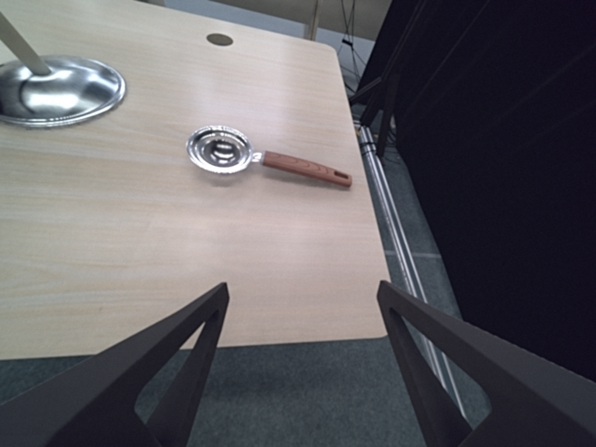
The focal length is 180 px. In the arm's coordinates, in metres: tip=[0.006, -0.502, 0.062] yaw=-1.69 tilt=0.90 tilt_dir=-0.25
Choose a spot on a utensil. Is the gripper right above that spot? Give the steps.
Utensil: at (231, 153)
Where the gripper would land: (287, 298)
Gap right in the image: about -0.078 m
Gap up in the image: about 0.172 m
Image right, in the arm's axes = (cos(yaw), sin(yaw)) = (cos(-1.69), sin(-1.69)) = (-0.119, -0.993)
Image up, in the arm's axes = (-sin(yaw), cos(yaw)) = (0.993, -0.119)
Move = gap right * image right + gap up * image up = -0.078 * (-0.119, -0.993) + 0.172 * (0.993, -0.119) = (0.180, 0.057) m
Target = tip + move = (0.006, -0.502) + (0.180, 0.057) = (0.186, -0.445) m
Length of the move = sqrt(0.180^2 + 0.057^2) = 0.189 m
Lined up (within 0.02 m)? 0.189 >= 0.02, so no
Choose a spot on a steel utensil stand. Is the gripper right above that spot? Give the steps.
Steel utensil stand: at (60, 95)
Where the gripper would land: (287, 298)
Gap right in the image: about -0.277 m
Gap up in the image: about 0.216 m
Image right, in the arm's axes = (cos(yaw), sin(yaw)) = (cos(-1.69), sin(-1.69)) = (-0.119, -0.993)
Image up, in the arm's axes = (-sin(yaw), cos(yaw)) = (0.993, -0.119)
Move = gap right * image right + gap up * image up = -0.277 * (-0.119, -0.993) + 0.216 * (0.993, -0.119) = (0.247, 0.249) m
Target = tip + move = (0.006, -0.502) + (0.247, 0.249) = (0.253, -0.253) m
Length of the move = sqrt(0.247^2 + 0.249^2) = 0.351 m
Lined up (within 0.02 m)? 0.351 >= 0.02, so no
